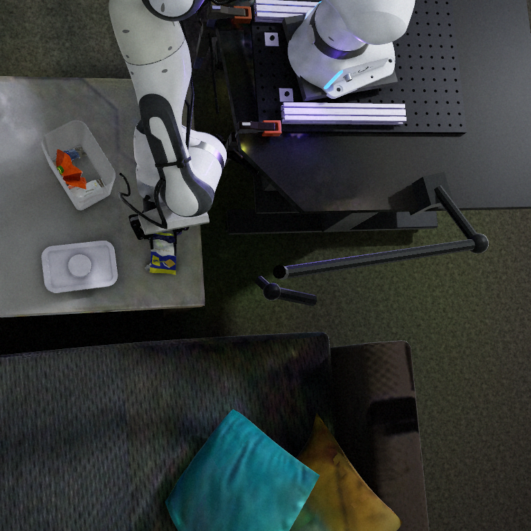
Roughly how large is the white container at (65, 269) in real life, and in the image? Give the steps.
True span: about 15.9 cm
Opposite edges: (42, 270), (116, 261)
Apparent span = sqrt((116 - 42)^2 + (270 - 261)^2) = 75 px
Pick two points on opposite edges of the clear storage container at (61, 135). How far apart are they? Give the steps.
True span: about 18.8 cm
Opposite edges: (57, 127), (101, 199)
Apparent span = sqrt((101 - 57)^2 + (199 - 127)^2) = 84 px
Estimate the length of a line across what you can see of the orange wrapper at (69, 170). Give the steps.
True span: about 9.7 cm
Opposite edges: (57, 150), (80, 187)
Apparent span = sqrt((80 - 57)^2 + (187 - 150)^2) = 44 px
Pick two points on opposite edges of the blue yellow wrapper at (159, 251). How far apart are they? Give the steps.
True span: about 5.8 cm
Opposite edges: (150, 251), (176, 253)
Apparent span = sqrt((176 - 150)^2 + (253 - 251)^2) = 26 px
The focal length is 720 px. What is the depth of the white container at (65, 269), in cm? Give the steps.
Distance from the camera = focal length * true span / apparent span = 720 * 15.9 / 75 = 152.6 cm
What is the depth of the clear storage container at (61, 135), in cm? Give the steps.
Distance from the camera = focal length * true span / apparent span = 720 * 18.8 / 84 = 161.1 cm
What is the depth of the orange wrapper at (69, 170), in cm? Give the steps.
Distance from the camera = focal length * true span / apparent span = 720 * 9.7 / 44 = 158.7 cm
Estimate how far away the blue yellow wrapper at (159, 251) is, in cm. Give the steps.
Distance from the camera = focal length * true span / apparent span = 720 * 5.8 / 26 = 160.6 cm
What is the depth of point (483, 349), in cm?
233.1
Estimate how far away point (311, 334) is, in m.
1.80
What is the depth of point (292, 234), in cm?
224.1
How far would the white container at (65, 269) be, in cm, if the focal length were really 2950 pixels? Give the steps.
Distance from the camera = focal length * true span / apparent span = 2950 * 15.9 / 75 = 625.4 cm
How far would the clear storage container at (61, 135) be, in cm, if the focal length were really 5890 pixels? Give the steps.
Distance from the camera = focal length * true span / apparent span = 5890 * 18.8 / 84 = 1318.2 cm
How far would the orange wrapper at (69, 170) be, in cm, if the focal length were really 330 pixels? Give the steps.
Distance from the camera = focal length * true span / apparent span = 330 * 9.7 / 44 = 72.7 cm
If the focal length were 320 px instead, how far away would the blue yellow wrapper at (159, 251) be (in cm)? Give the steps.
Distance from the camera = focal length * true span / apparent span = 320 * 5.8 / 26 = 71.4 cm
